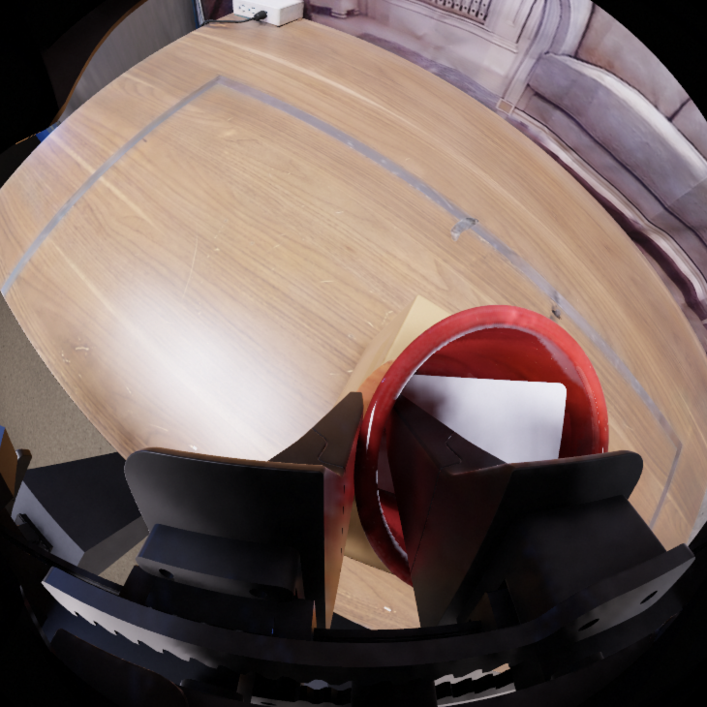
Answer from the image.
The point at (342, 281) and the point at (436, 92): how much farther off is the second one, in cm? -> about 8.1 cm
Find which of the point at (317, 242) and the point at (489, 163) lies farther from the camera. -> the point at (489, 163)
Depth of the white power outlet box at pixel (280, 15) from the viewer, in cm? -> about 39.0 cm
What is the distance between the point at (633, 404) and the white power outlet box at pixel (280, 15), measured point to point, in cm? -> about 91.6 cm
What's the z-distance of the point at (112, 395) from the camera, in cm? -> about 29.3 cm
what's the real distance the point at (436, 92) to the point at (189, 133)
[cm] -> about 39.6 cm
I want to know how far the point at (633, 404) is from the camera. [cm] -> about 39.2 cm
